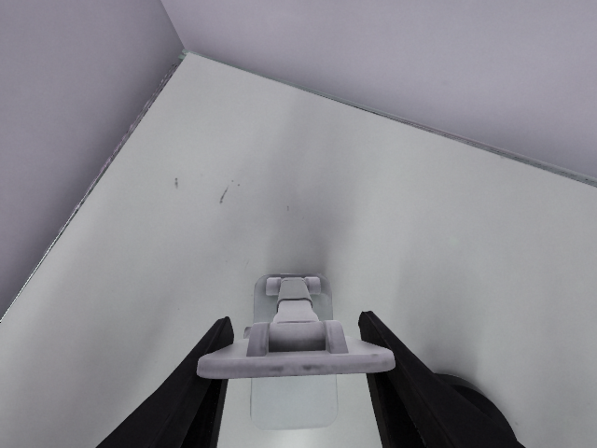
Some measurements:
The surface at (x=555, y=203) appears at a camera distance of 25 cm.
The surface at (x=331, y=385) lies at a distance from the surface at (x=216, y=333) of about 13 cm.
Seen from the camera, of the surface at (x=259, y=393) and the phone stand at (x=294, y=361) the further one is the surface at (x=259, y=393).
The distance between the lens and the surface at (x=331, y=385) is 16 cm.
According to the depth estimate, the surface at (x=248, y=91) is 28 cm from the camera.
